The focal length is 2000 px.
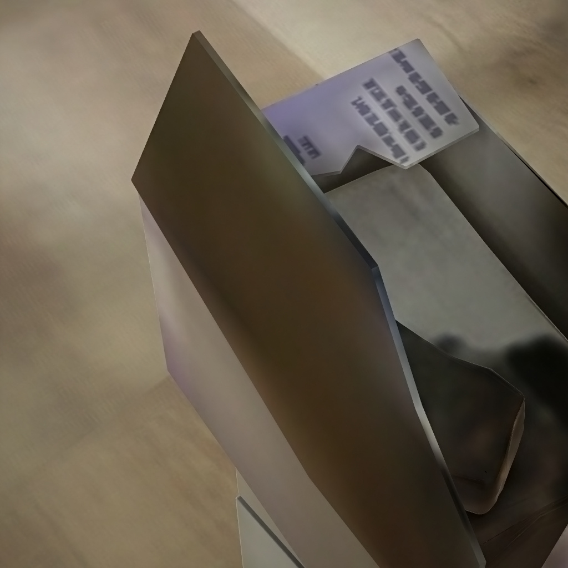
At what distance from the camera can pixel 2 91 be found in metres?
1.792

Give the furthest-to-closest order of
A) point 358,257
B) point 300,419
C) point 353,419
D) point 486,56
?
point 486,56
point 300,419
point 353,419
point 358,257

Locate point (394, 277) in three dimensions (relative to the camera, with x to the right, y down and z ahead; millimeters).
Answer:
(46, -3, 835)

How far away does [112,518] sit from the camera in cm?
154.6

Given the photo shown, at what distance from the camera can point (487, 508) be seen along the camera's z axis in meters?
0.758

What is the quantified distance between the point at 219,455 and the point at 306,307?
0.904 meters

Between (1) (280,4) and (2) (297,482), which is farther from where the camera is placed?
(1) (280,4)

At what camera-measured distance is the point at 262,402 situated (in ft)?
2.607

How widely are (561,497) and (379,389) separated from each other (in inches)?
6.08

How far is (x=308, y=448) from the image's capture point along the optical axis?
2.496 feet

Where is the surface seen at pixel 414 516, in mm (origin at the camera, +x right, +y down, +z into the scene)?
(44, 79, 685)

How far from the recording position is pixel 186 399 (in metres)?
1.605

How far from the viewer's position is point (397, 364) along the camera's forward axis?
0.628 m

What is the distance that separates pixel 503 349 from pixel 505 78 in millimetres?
1002

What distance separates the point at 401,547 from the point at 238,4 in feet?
3.891

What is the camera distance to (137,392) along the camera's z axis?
5.282ft

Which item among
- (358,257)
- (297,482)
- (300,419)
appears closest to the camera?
(358,257)

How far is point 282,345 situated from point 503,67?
3.627 feet

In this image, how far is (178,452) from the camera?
5.177 feet

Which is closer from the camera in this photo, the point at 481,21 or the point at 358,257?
the point at 358,257

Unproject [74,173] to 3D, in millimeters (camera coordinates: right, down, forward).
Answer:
(-182, -96, 1738)

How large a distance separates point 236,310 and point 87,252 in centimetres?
94.3

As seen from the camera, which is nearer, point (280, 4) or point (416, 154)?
point (416, 154)
